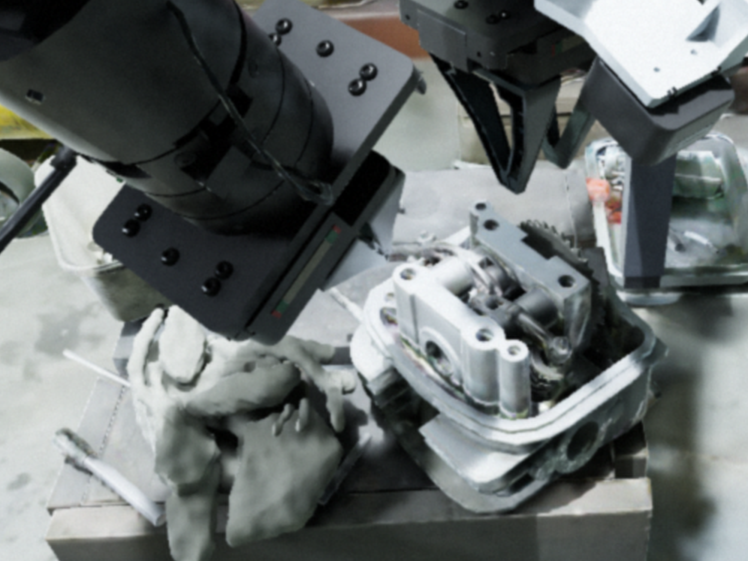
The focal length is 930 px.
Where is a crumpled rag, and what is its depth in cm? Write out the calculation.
Position in the image: (255, 416)
Endpoints: (154, 451), (343, 402)
Apparent size = √((343 - 154)² + (451 - 402)²) = 195 px
Physical size ≈ 9.3 cm
Distance from the camera = focal length × physical size / apparent size = 930 × 9.3 / 195 = 44.4 cm
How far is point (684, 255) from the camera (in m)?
1.076
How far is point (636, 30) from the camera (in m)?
0.338
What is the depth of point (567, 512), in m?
0.465
